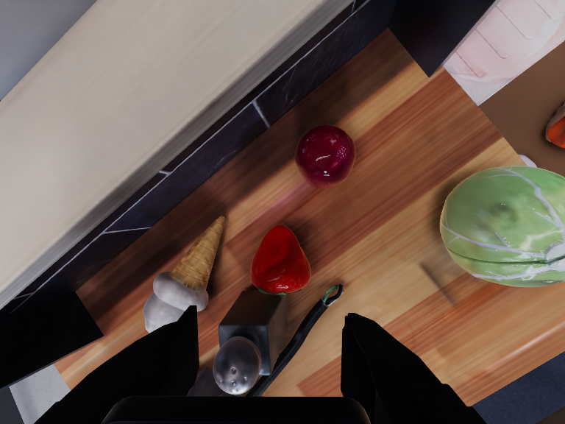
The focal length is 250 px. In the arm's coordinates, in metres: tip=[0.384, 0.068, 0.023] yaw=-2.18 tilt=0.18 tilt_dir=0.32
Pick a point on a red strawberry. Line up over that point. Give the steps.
Red strawberry: pixel (287, 264)
Going straight down, the gripper lands at: (289, 290)
Gap right in the picture ≈ -0.001 m
Gap up in the picture ≈ 0.017 m
Picture right, in the arm's axes = (cos(yaw), sin(yaw)) = (cos(-2.18), sin(-2.18)) = (-0.572, -0.820)
Picture up, in the arm's axes = (-sin(yaw), cos(yaw)) = (0.820, -0.572)
Move = gap right × picture right + gap up × picture up = -0.001 × (-0.572, -0.820) + 0.017 × (0.820, -0.572) = (0.015, -0.009) m
New position = tip + move = (0.384, 0.068) + (0.015, -0.009) = (0.399, 0.059) m
Distance to move = √(0.015² + (-0.009)²) = 0.017 m
Lined up already (within 0.02 m)? 0.017 < 0.02, so yes
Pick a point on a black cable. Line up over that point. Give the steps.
Black cable: pixel (301, 333)
Going straight down, the gripper lands at: (289, 290)
Gap right in the picture ≈ 0.007 m
Gap up in the picture ≈ -0.036 m
Picture right, in the arm's axes = (cos(yaw), sin(yaw)) = (cos(-2.18), sin(-2.18)) = (-0.572, -0.820)
Picture up, in the arm's axes = (-sin(yaw), cos(yaw)) = (0.820, -0.572)
Move = gap right × picture right + gap up × picture up = 0.007 × (-0.572, -0.820) + (-0.036) × (0.820, -0.572) = (-0.034, 0.015) m
New position = tip + move = (0.384, 0.068) + (-0.034, 0.015) = (0.350, 0.083) m
Distance to move = √((-0.034)² + 0.015²) = 0.037 m
Lined up already (within 0.02 m)? 0.037 ≥ 0.02, so no
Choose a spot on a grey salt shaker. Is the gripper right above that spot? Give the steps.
Grey salt shaker: pixel (259, 327)
Going straight down, the gripper lands at: (289, 290)
Gap right in the picture ≈ -0.014 m
Gap up in the picture ≈ -0.015 m
Picture right, in the arm's axes = (cos(yaw), sin(yaw)) = (cos(-2.18), sin(-2.18)) = (-0.572, -0.820)
Picture up, in the arm's axes = (-sin(yaw), cos(yaw)) = (0.820, -0.572)
Move = gap right × picture right + gap up × picture up = -0.014 × (-0.572, -0.820) + (-0.015) × (0.820, -0.572) = (-0.004, 0.020) m
New position = tip + move = (0.384, 0.068) + (-0.004, 0.020) = (0.380, 0.088) m
Distance to move = √((-0.004)² + 0.020²) = 0.02040 m
Lined up (within 0.02 m)? 0.02040 ≥ 0.02, so no
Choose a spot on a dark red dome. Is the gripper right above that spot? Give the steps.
Dark red dome: pixel (330, 150)
Going straight down, the gripper lands at: (289, 290)
Gap right in the picture ≈ 0.024 m
Gap up in the picture ≈ 0.084 m
Picture right, in the arm's axes = (cos(yaw), sin(yaw)) = (cos(-2.18), sin(-2.18)) = (-0.572, -0.820)
Picture up, in the arm's axes = (-sin(yaw), cos(yaw)) = (0.820, -0.572)
Move = gap right × picture right + gap up × picture up = 0.024 × (-0.572, -0.820) + 0.084 × (0.820, -0.572) = (0.055, -0.068) m
New position = tip + move = (0.384, 0.068) + (0.055, -0.068) = (0.439, 0.000) m
Distance to move = √(0.055² + (-0.068)²) = 0.087 m
Lined up (within 0.02 m)? 0.087 ≥ 0.02, so no
